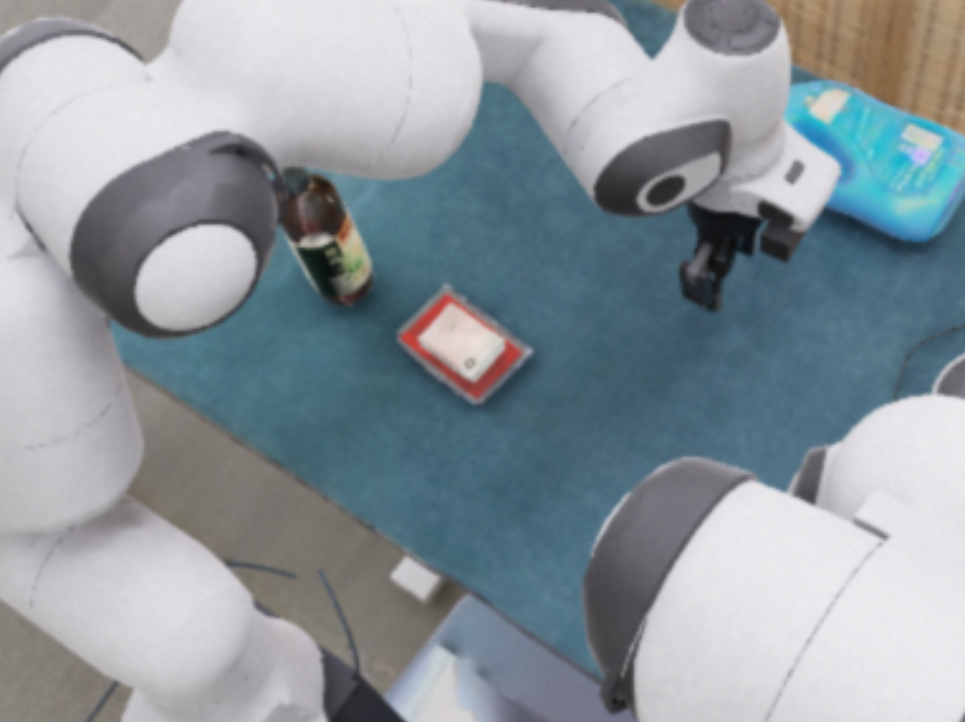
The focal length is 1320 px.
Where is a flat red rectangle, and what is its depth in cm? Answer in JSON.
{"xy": [501, 364], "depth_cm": 135.6}
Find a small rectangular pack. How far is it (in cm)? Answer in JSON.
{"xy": [473, 359], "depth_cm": 133.4}
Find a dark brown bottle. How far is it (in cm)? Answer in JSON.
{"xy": [344, 276], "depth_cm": 136.1}
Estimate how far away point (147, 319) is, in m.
0.686
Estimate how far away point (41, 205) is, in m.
0.686
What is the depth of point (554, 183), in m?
1.458
